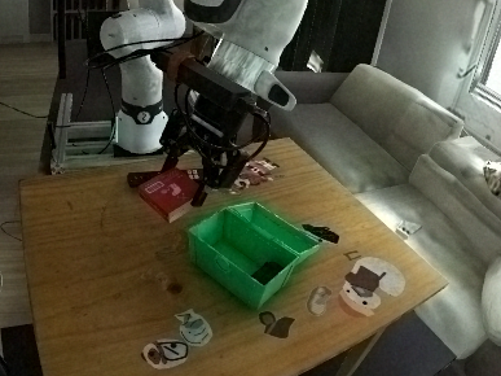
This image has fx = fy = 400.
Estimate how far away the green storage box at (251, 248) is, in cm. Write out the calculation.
True span ~ 14.5 cm
Opposite edges: (209, 216), (288, 277)
Apparent span = sqrt((288 - 209)**2 + (277 - 216)**2) = 100 px
Depth = focal length * true span / apparent span = 400 * 14.5 / 100 = 58.0 cm
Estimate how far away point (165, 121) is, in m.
1.094
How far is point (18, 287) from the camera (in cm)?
135.9
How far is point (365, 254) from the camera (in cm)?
62.5
